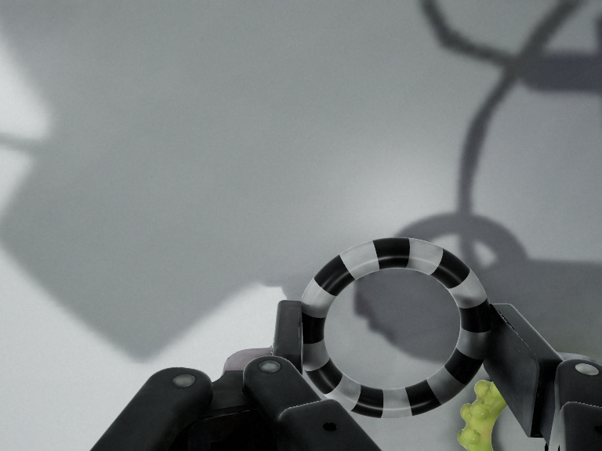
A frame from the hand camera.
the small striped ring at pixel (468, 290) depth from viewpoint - 15.6 centimeters
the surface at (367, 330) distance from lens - 20.9 centimeters
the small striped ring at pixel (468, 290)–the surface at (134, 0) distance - 14.2 centimeters
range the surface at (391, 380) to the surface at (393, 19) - 13.6 centimeters
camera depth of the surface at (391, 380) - 21.4 centimeters
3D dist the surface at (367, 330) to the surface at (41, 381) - 13.4 centimeters
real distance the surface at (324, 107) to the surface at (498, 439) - 15.3 centimeters
